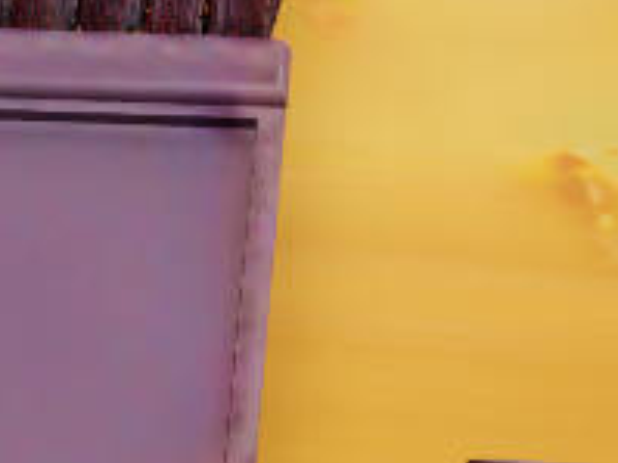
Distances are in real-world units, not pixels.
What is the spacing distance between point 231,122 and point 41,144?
1.9 centimetres

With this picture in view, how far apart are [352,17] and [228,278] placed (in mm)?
42

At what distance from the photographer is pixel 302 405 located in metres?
0.187

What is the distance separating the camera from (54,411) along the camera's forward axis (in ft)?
0.576

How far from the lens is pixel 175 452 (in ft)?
0.572

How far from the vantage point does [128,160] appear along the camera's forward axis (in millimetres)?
192

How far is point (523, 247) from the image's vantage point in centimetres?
20.0

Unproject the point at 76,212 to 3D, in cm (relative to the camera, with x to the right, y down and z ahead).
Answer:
(-2.3, -0.2, 18.8)

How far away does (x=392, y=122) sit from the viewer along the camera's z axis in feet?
0.680

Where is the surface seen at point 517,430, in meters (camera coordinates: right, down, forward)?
(0.020, 0.019, 0.188)

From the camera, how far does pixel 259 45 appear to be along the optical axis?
19.7 cm

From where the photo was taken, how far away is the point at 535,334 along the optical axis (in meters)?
0.194

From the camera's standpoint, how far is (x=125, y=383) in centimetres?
17.8

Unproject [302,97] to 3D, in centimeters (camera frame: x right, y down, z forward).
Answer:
(-0.1, -1.4, 20.8)
